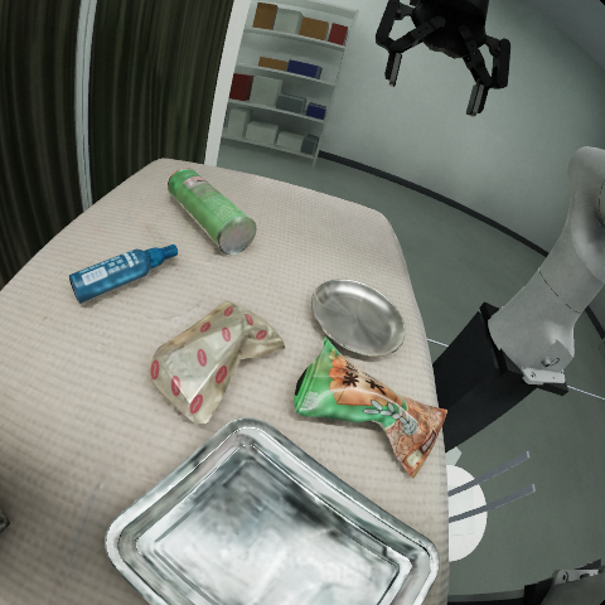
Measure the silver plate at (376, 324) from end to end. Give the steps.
True span ≈ 14.0 cm
Edges: (312, 295), (403, 340)
Span in pixels = sqrt((403 - 312)^2 + (340 - 295)^2) = 102 px
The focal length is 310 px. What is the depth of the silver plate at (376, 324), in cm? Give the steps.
Depth = focal length * true span / span in pixels = 310 * 14.0 / 102 = 42.5 cm
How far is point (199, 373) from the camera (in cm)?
27.3
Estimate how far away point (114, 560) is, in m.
0.15
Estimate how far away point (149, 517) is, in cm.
19.2
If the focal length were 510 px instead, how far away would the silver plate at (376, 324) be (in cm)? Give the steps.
Depth = focal length * true span / span in pixels = 510 * 14.0 / 102 = 70.0 cm
